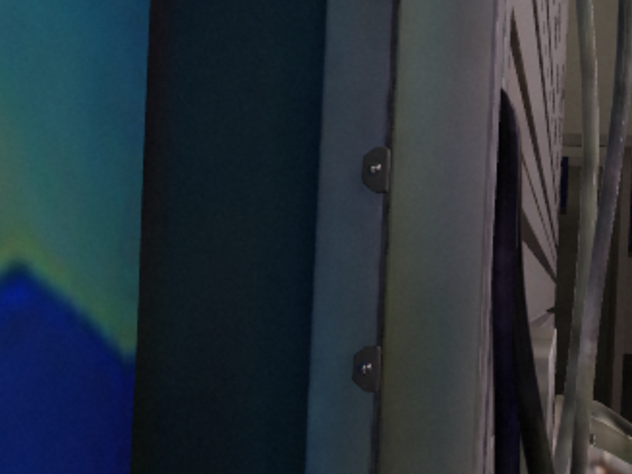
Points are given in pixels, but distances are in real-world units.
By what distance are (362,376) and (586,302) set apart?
4.9cm

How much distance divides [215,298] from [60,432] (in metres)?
0.043

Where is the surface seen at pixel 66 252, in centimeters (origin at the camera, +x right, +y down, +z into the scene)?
(-4.3, 0.3, 18.2)

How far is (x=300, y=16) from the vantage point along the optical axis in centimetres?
21.0

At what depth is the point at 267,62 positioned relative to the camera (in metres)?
0.211

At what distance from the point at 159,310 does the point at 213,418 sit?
2.5 centimetres

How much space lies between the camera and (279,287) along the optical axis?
208mm

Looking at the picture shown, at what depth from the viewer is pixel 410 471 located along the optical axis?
0.196 metres

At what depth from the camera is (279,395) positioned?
0.676 ft

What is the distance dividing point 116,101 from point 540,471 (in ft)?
0.367

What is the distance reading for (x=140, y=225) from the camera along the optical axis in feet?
0.703

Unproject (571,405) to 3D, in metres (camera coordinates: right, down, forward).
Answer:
(0.056, 0.037, 0.214)

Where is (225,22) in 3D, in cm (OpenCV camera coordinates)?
(-1.8, -4.4, 21.4)

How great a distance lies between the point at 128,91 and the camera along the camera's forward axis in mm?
208

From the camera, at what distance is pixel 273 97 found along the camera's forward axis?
0.210 m

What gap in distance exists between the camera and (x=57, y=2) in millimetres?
180

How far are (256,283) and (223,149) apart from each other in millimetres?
29

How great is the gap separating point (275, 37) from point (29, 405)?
3.48 inches
